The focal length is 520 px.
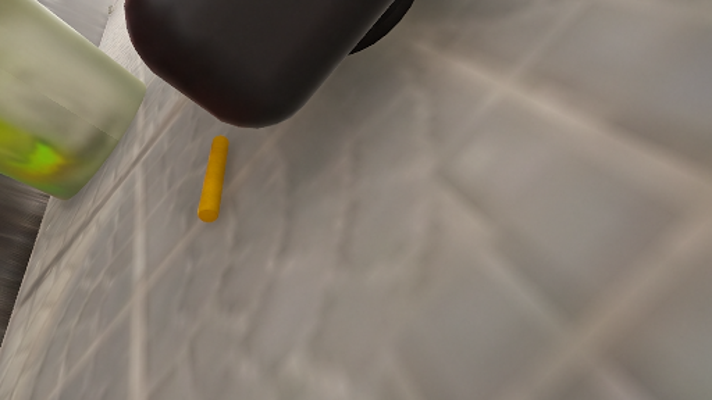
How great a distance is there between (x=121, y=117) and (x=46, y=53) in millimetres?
92

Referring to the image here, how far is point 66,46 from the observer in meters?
0.54

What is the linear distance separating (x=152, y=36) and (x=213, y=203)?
0.13 metres

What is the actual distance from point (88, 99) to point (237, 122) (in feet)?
1.46

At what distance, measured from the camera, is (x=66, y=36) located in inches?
21.64

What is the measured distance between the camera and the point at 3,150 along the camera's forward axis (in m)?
0.53

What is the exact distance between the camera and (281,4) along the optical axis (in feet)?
0.52

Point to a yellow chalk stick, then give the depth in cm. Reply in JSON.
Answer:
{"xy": [210, 204], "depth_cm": 27.7}

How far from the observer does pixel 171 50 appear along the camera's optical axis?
0.513ft

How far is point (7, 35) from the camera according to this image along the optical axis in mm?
497

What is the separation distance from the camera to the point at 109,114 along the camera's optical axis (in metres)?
0.56

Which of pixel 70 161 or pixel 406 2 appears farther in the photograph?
pixel 70 161

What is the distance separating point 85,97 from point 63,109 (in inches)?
0.99

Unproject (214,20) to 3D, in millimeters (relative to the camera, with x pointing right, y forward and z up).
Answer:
(-41, 153, 53)

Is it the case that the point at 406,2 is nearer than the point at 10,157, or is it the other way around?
the point at 406,2

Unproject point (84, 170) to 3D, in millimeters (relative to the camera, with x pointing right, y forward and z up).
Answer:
(-295, 564, 32)

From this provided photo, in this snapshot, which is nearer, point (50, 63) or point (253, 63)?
point (253, 63)

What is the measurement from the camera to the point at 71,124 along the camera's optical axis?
53.9 centimetres
